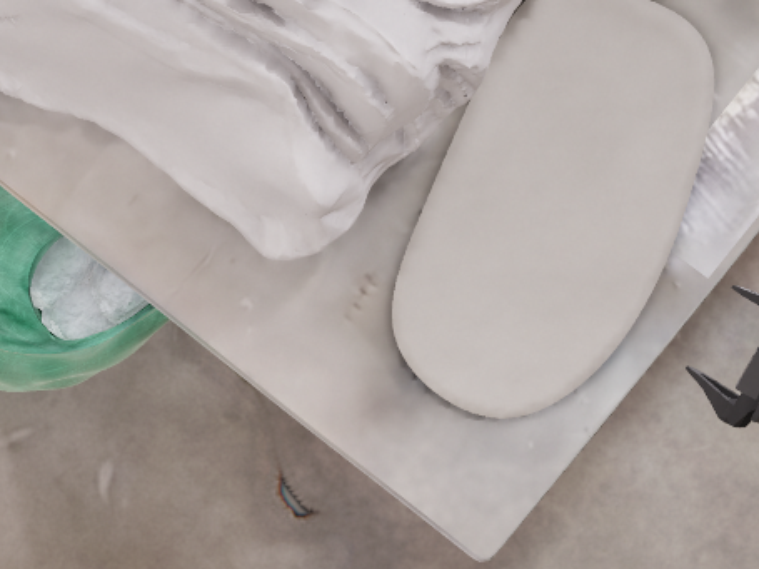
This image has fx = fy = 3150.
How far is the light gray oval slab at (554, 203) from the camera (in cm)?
320.2
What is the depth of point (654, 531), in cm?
391.7
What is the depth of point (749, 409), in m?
3.051
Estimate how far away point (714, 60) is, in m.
3.211
